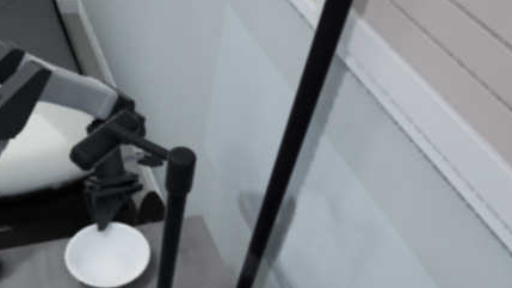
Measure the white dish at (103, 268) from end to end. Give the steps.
Physical span: about 15.6 cm
Edges: (65, 255), (150, 255)
Span in pixels = 150 - 65 = 85 px
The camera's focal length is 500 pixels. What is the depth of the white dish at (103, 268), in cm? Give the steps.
Distance = focal length * physical span / span in pixels = 500 * 15.6 / 85 = 91.8 cm
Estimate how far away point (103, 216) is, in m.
0.987
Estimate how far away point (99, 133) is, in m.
0.529
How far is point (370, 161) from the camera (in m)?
0.798
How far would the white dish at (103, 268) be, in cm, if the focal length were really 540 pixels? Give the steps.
Distance = focal length * physical span / span in pixels = 540 * 15.6 / 85 = 99.1 cm
